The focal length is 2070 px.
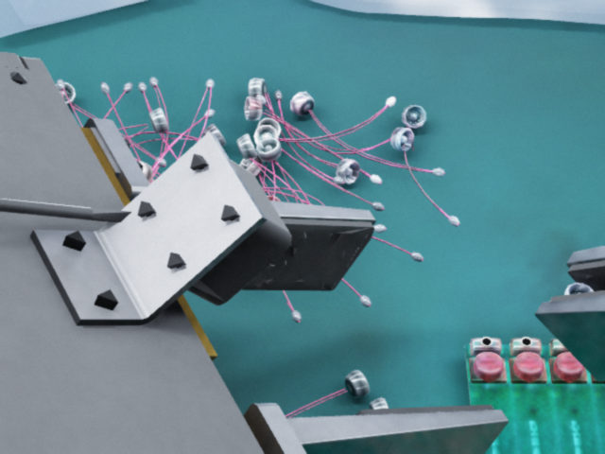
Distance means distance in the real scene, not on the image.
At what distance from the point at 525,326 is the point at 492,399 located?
0.106 ft

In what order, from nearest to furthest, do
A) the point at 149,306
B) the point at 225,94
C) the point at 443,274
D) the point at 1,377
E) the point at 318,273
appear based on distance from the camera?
the point at 1,377 < the point at 149,306 < the point at 318,273 < the point at 443,274 < the point at 225,94

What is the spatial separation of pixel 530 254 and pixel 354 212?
8.0cm

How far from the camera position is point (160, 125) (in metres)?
0.610

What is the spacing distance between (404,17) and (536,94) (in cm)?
5.2

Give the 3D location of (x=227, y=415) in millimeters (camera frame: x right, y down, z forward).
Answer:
(-16, 40, 439)

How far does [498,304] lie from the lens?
588 mm

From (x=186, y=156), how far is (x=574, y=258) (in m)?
0.105

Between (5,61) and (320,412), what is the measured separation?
0.134 m

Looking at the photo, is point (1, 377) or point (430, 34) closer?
point (1, 377)

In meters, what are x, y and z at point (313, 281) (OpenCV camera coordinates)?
(0.003, 0.014, 0.547)

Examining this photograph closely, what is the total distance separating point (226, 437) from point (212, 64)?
23.2 centimetres

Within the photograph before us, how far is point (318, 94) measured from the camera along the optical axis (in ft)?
2.094

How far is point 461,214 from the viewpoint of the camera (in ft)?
1.998

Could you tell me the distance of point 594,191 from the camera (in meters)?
0.617

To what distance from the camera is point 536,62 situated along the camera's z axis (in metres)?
0.651

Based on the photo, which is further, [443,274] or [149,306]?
[443,274]

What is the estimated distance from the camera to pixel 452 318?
0.584m

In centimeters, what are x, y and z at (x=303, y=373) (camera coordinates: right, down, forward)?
(0.0, 4.0, 56.9)

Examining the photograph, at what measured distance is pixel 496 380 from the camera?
1.842ft

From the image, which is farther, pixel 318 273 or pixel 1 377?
pixel 318 273

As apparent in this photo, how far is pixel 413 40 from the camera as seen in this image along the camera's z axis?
65.5 cm

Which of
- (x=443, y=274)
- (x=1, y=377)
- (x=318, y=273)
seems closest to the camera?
(x=1, y=377)
